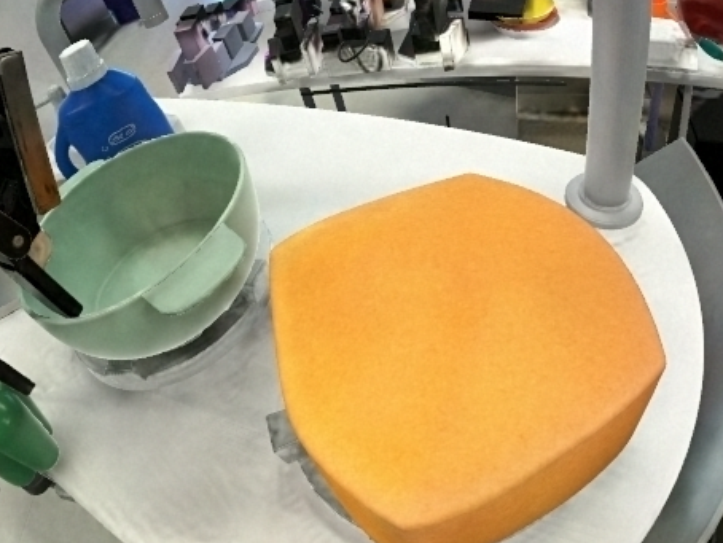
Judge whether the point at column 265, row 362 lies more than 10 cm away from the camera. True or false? True.
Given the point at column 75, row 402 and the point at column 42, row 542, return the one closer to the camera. Of the point at column 75, row 402 and the point at column 42, row 542, nearest the camera position is the point at column 75, row 402.
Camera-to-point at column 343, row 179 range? In this image, the depth of the point at column 343, row 179 is roughly 33.5 cm.
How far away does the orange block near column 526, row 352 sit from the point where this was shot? From the lens, the orange block near column 526, row 352 is about 14.0 cm away.
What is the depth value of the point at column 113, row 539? The distance between the lens and the point at column 113, row 539 is 111.1 cm.
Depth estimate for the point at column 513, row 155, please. In this image, the depth of the point at column 513, row 155 is roughly 31.8 cm.
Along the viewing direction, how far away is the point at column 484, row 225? From where the picture was taken, the point at column 484, row 225 is about 17.2 cm away.
